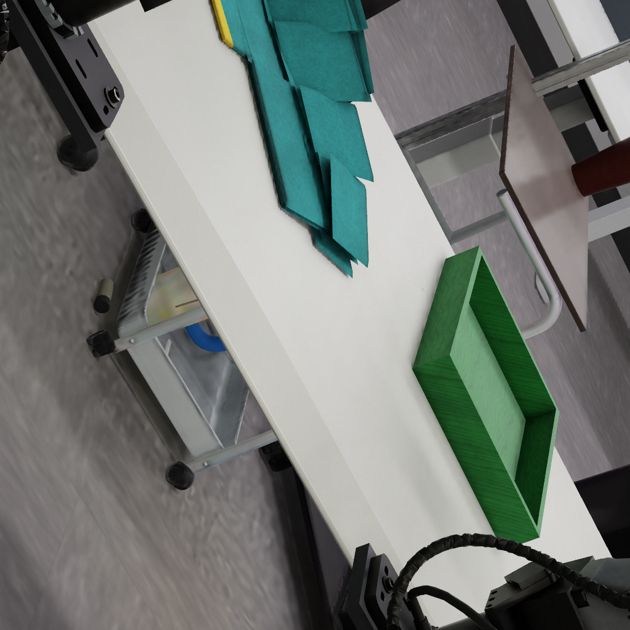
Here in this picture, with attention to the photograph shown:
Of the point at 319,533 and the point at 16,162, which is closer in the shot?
the point at 16,162

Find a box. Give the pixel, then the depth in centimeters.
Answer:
(472,359), 244.8 centimeters

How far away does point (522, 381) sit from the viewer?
254.1cm

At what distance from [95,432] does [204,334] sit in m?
0.339

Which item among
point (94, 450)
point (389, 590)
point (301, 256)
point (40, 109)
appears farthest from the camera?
point (40, 109)

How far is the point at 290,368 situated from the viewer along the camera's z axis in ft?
6.376

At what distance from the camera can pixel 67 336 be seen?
11.475ft

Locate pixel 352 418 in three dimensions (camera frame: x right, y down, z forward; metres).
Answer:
(0.031, 0.088, 2.036)

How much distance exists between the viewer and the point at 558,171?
3.688m

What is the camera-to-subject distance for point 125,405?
3.602 metres

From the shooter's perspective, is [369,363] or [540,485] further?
[540,485]

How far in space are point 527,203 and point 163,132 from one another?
1.589 meters

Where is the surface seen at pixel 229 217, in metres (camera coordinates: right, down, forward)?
(-0.069, -0.078, 1.934)

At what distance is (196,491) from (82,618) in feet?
1.816

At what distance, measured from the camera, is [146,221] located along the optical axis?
3878mm

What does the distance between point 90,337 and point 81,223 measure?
0.745 ft

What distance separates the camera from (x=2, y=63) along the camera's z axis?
3.645 metres

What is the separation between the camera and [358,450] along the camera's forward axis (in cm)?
202.0
